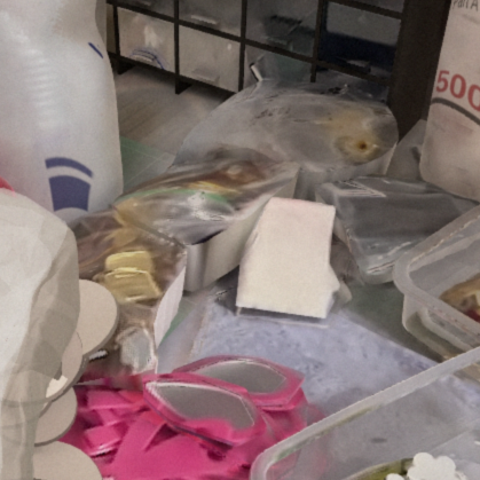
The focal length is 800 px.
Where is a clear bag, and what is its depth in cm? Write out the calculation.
Position in the image: (277, 128)
Edge pixels: (208, 113), (389, 162)
Apparent size = sqrt((389 - 208)**2 + (162 - 113)**2) = 188 px
True size ~ 11.4 cm
Distance = focal length * true size / apparent size = 800 * 11.4 / 188 = 48.5 cm
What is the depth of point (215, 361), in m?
0.34
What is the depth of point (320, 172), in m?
0.45
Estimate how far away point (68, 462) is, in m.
0.30
